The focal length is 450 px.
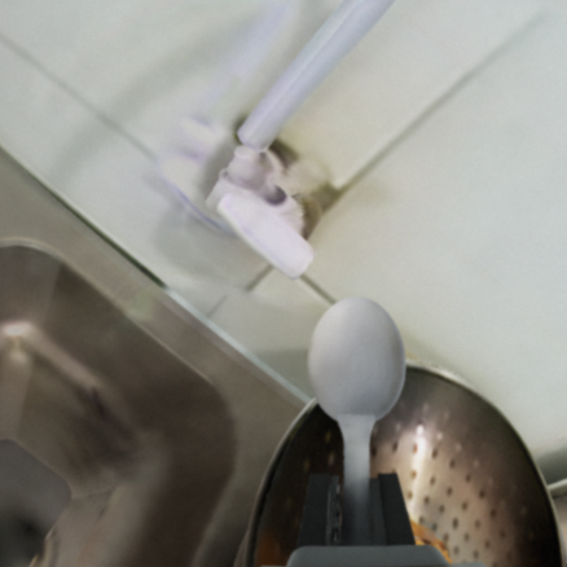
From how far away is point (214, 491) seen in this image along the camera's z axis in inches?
13.90

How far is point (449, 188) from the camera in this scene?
283mm

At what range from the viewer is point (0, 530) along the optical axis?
1.043 ft

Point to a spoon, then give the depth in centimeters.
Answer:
(352, 343), 18.5 centimeters

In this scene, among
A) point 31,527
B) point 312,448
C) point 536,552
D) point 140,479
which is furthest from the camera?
point 140,479

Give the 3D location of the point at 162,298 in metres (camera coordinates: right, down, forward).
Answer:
(-0.114, 0.012, 0.417)

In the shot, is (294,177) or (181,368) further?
(181,368)

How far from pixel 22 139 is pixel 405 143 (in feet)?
1.180

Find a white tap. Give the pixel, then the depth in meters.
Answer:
(256, 219), 0.278 meters

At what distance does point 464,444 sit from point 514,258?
0.504 ft

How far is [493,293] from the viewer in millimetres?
312

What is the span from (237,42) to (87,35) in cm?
13.4

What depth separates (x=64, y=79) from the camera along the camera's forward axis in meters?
0.336

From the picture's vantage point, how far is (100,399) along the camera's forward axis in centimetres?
43.3

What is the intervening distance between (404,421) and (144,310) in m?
0.245

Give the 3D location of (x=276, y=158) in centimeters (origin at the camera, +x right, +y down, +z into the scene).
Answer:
(-0.6, -8.9, 31.7)

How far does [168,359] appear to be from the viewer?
0.396m

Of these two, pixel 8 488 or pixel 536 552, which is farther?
pixel 8 488

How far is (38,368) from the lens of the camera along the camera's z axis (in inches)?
16.59
